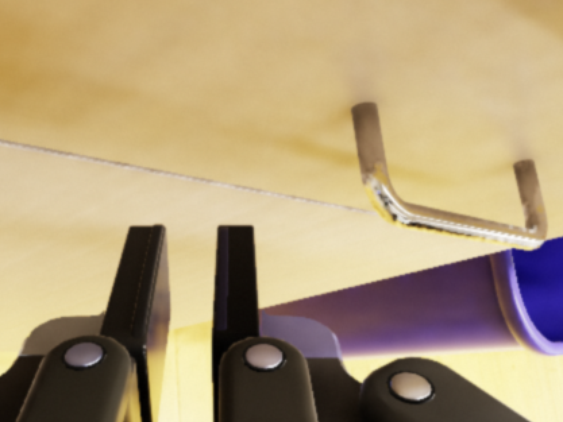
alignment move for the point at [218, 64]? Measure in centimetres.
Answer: right by 0 centimetres and up by 3 centimetres
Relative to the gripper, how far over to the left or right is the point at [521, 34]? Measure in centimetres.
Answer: right by 8 centimetres
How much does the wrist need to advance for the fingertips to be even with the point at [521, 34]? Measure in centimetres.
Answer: 6 centimetres
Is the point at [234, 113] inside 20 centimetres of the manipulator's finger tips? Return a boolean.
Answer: true
